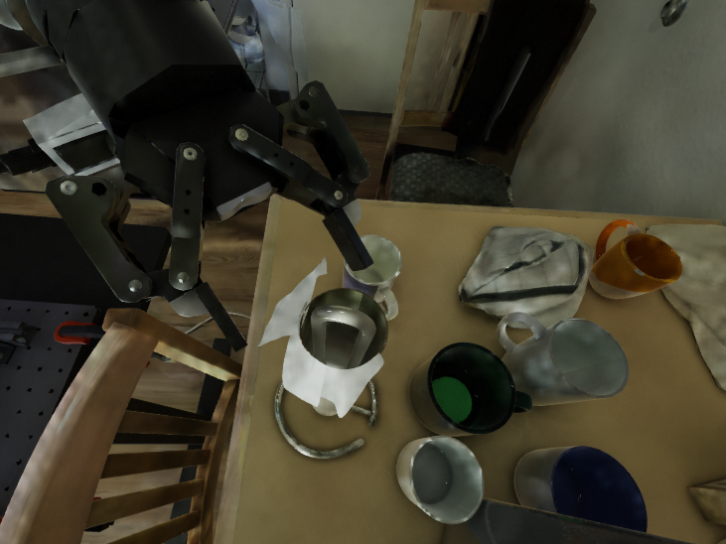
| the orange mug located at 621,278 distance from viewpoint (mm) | 489 |
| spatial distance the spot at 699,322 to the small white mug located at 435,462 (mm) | 489 |
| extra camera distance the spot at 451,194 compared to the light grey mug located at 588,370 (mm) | 635 |
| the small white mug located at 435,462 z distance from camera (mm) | 385 |
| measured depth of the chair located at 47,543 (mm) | 249 |
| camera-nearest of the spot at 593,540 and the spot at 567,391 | spot at 593,540 |
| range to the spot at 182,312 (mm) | 145 |
